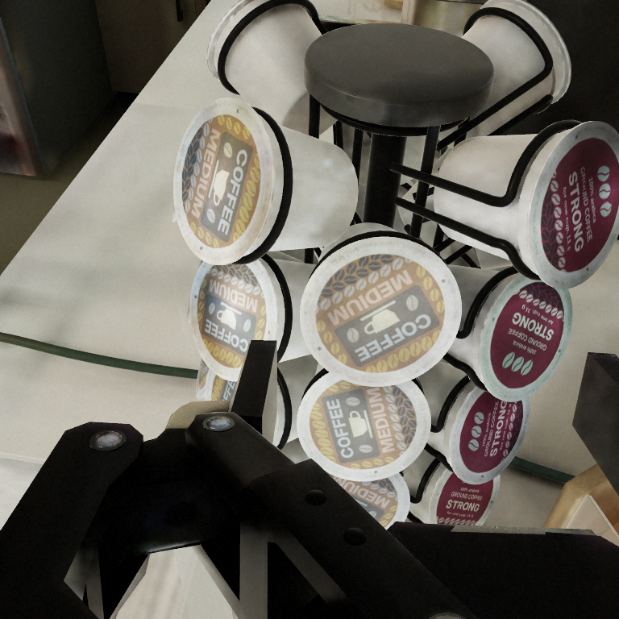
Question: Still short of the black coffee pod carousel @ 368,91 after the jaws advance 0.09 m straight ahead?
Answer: no

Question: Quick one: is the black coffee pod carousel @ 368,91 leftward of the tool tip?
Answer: yes

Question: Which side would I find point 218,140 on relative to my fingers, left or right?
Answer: left

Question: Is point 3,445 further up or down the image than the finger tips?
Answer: down

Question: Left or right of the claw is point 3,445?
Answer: left

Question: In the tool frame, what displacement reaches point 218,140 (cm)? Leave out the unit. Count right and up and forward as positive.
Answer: (-5.8, 5.2, 4.9)

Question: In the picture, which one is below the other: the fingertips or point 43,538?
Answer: point 43,538

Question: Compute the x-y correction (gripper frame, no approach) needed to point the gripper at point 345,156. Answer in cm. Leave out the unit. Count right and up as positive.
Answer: (-1.8, 4.4)

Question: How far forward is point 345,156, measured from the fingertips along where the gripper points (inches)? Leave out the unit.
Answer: 2.7

